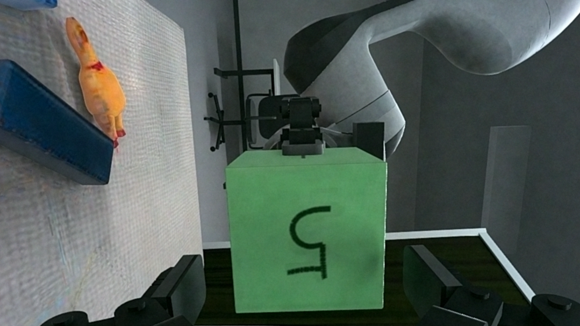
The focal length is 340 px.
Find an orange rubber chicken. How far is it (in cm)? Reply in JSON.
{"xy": [107, 99], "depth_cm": 41.2}
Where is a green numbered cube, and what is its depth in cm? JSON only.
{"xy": [290, 221], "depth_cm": 15.1}
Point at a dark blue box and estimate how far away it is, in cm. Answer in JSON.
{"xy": [1, 110], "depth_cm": 26.4}
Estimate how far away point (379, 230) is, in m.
0.15
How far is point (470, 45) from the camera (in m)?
0.44
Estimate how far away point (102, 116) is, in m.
0.42
